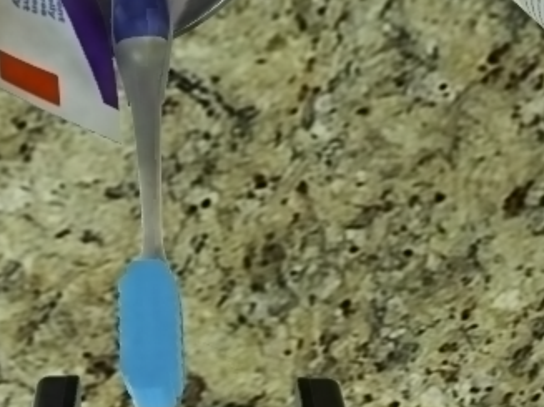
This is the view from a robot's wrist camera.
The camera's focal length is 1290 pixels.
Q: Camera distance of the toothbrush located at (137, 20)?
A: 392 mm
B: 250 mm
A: B
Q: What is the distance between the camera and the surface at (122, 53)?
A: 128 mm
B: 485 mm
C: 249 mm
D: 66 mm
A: C
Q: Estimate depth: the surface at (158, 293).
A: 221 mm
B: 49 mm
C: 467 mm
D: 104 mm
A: A
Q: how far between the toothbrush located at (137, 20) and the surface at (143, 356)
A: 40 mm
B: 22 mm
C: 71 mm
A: C
